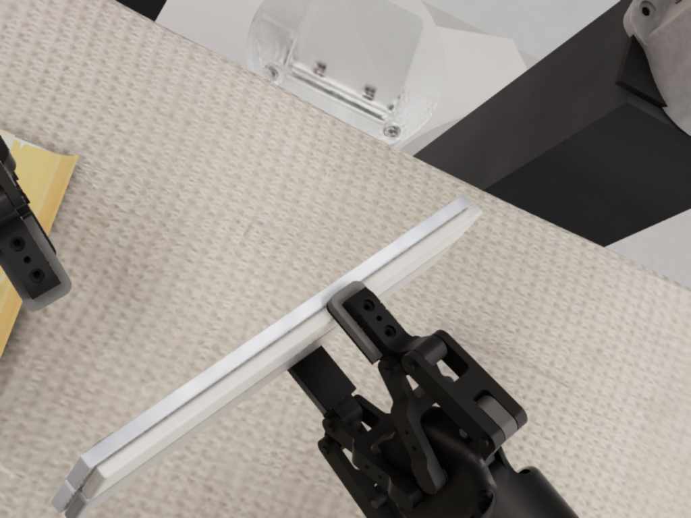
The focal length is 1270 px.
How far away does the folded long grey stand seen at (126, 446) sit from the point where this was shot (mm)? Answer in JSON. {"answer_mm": 542}
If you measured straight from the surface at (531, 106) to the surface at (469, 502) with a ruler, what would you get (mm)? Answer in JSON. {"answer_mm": 708}
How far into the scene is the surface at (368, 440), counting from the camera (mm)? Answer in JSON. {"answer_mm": 646}
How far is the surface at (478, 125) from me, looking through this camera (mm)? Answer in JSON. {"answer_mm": 1377}
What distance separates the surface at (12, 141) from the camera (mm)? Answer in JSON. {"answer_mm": 836}
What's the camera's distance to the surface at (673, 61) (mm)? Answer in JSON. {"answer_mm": 1026}
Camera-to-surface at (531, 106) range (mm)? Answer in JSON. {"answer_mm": 1247}
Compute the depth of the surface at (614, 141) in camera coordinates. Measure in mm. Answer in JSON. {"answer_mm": 1102}
